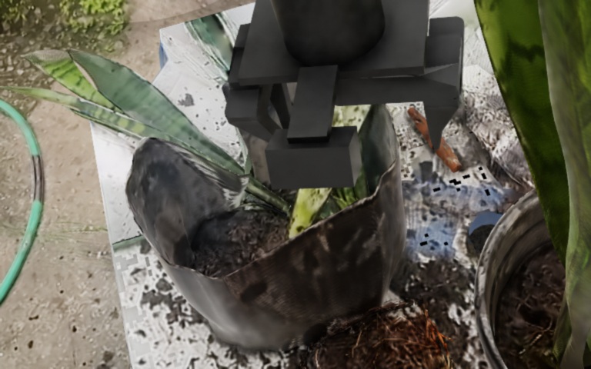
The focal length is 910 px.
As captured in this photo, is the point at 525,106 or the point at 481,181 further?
the point at 481,181

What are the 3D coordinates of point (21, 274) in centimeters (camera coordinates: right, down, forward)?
(-44.7, 14.8, 149.0)

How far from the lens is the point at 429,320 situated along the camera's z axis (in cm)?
74.8

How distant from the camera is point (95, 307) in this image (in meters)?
1.451

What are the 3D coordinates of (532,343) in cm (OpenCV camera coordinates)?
(16.7, 11.2, 64.5)

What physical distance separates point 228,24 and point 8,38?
0.917m

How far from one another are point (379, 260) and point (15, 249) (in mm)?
979

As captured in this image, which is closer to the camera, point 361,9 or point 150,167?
point 361,9

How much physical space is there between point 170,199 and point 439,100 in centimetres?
29.2

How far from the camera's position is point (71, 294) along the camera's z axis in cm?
146.6

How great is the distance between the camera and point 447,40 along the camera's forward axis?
51.2cm

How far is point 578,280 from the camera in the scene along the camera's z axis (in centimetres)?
36.4

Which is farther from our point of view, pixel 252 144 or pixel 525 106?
pixel 252 144

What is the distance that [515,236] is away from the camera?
2.121ft

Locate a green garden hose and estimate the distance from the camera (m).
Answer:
(7, 281), 1.470 m

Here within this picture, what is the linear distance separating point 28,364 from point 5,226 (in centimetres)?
25.0

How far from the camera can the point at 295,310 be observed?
700 millimetres

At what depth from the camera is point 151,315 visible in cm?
79.9
